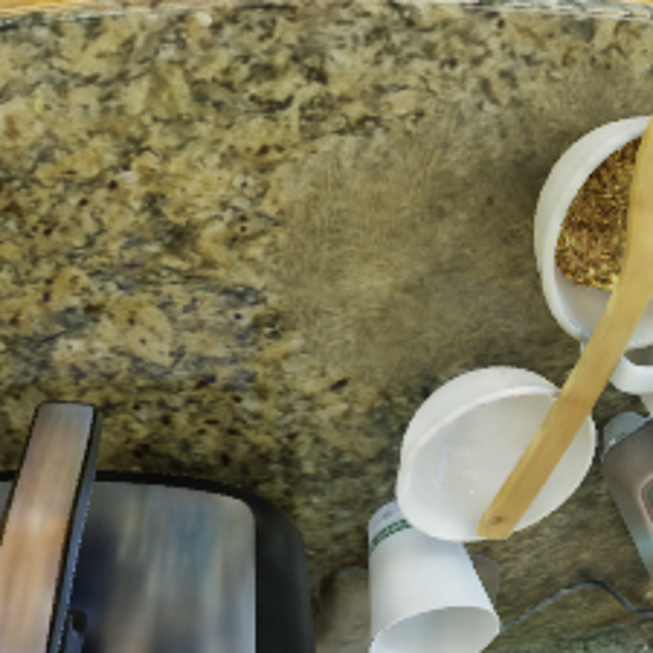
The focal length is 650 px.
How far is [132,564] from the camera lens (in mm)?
316

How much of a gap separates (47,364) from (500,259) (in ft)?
0.928

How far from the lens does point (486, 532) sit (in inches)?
15.80

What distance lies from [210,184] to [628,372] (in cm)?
24.8

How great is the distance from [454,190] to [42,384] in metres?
0.279

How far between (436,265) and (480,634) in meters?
0.260

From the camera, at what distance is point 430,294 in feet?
1.255

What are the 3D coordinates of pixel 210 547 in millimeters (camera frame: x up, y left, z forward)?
(-121, 61, 340)

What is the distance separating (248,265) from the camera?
0.359 meters

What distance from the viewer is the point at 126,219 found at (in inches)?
13.26

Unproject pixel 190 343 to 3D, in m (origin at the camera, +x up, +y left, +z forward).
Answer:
(-0.011, 0.081, 0.383)

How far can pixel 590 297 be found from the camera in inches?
14.19

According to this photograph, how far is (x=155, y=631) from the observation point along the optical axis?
286mm

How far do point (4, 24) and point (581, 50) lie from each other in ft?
1.002

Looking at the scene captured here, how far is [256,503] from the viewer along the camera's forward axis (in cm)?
38.9

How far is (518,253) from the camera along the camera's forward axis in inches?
14.75

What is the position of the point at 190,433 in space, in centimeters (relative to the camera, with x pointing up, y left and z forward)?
(-7.2, 8.8, 42.0)
